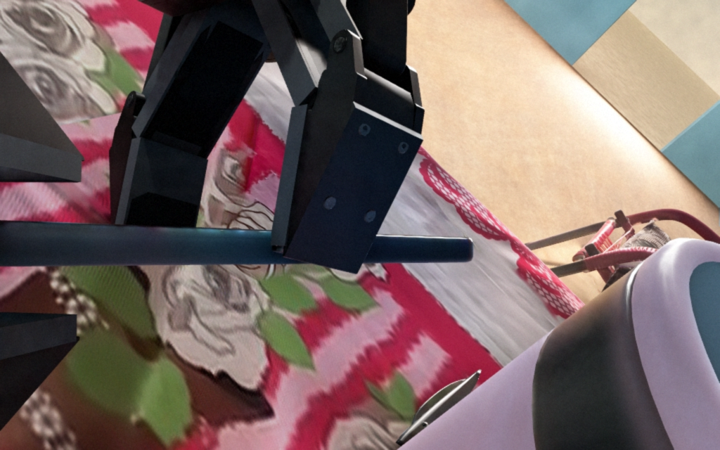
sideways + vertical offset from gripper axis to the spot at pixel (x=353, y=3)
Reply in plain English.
2.9 inches right and 2.5 inches up should do it.

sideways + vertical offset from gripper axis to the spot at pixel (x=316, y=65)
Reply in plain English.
2.5 inches right and 1.9 inches up should do it.

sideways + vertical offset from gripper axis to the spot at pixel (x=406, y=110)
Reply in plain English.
3.4 inches right and 1.4 inches up should do it.

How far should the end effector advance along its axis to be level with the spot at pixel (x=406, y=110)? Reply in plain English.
Roughly 1.1 inches ahead of the tips.

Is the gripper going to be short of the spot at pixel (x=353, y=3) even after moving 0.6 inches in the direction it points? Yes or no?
yes

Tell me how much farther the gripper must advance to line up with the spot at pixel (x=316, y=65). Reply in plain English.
Estimated 1.1 inches.

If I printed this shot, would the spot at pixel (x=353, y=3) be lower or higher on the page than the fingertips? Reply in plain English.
In the shot, the spot at pixel (x=353, y=3) appears higher than the fingertips.

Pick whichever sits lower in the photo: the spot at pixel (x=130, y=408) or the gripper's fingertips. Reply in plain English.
The spot at pixel (x=130, y=408) is lower in the photo.

